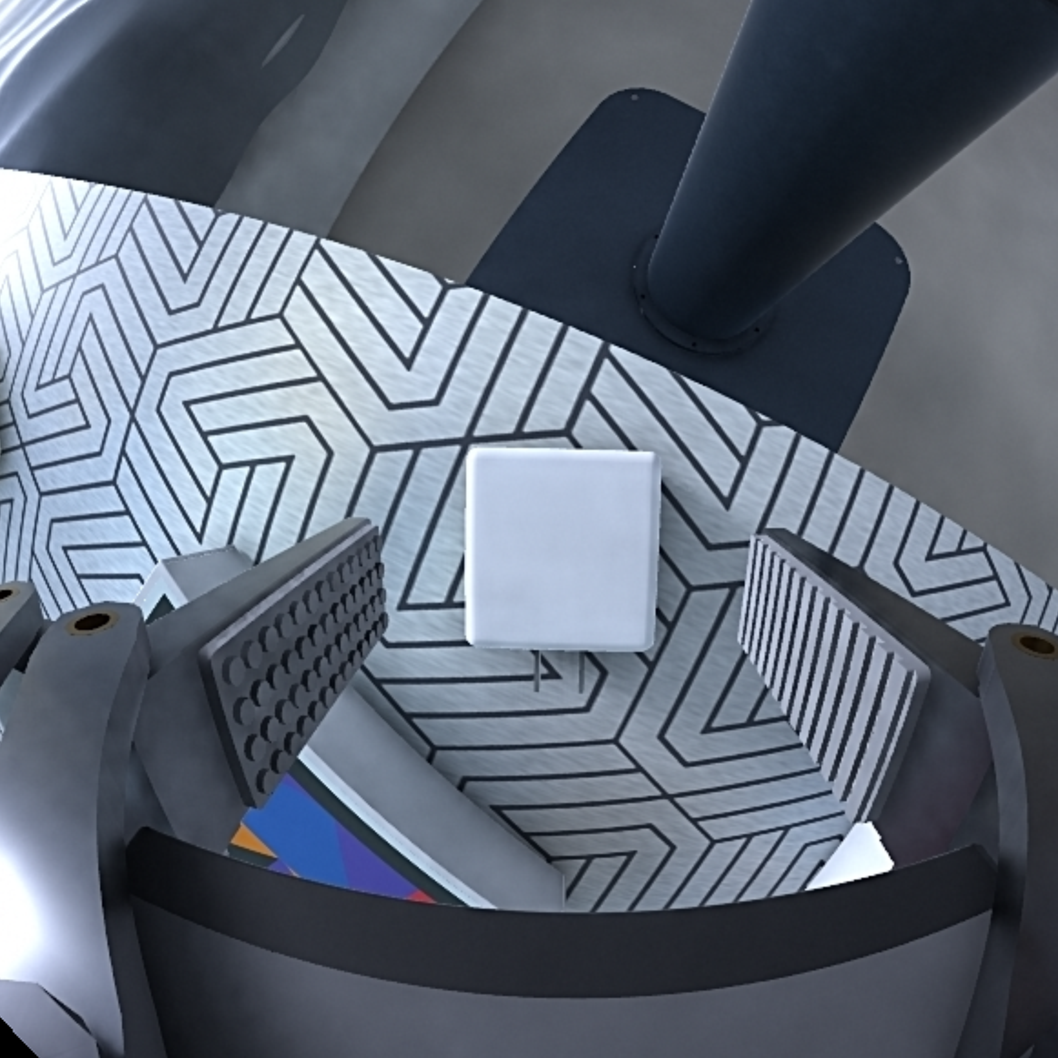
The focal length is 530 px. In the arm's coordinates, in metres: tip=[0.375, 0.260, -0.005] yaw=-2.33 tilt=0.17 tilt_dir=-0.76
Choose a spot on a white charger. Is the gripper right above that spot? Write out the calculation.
White charger: pixel (576, 587)
Going straight down, the gripper lands at: (566, 555)
Gap right in the picture ≈ 0.003 m
Gap up in the picture ≈ -0.008 m
Picture right, in the arm's axes = (cos(yaw), sin(yaw)) = (cos(-2.33), sin(-2.33)) = (-0.688, -0.725)
Picture up, in the arm's axes = (-sin(yaw), cos(yaw)) = (0.725, -0.688)
Move = gap right × picture right + gap up × picture up = 0.003 × (-0.688, -0.725) + (-0.008) × (0.725, -0.688) = (-0.008, 0.003) m
New position = tip + move = (0.375, 0.260) + (-0.008, 0.003) = (0.367, 0.263) m
Distance to move = √((-0.008)² + 0.003²) = 0.009 m
Lined up (within 0.02 m)? 0.009 < 0.02, so yes
